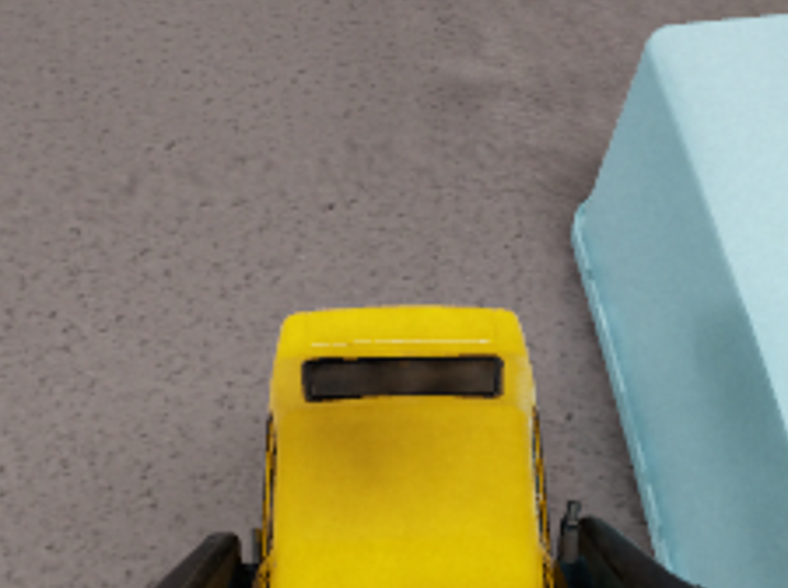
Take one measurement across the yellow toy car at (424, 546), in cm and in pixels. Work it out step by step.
Physical size ≈ 4.0 cm
Edge pixels: (259, 552), (549, 542)
Size in the image = √((549 - 259)² + (552 - 542)²) = 290 px
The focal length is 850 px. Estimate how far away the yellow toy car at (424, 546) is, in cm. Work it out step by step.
Depth = focal length × physical size / size in the image = 850 × 4.0 / 290 = 11.7 cm
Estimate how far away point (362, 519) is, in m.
0.11
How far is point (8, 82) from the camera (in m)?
0.38
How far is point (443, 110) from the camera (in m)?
0.38
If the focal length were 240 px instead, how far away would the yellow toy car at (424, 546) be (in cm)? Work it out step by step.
Depth = focal length × physical size / size in the image = 240 × 4.0 / 290 = 3.3 cm
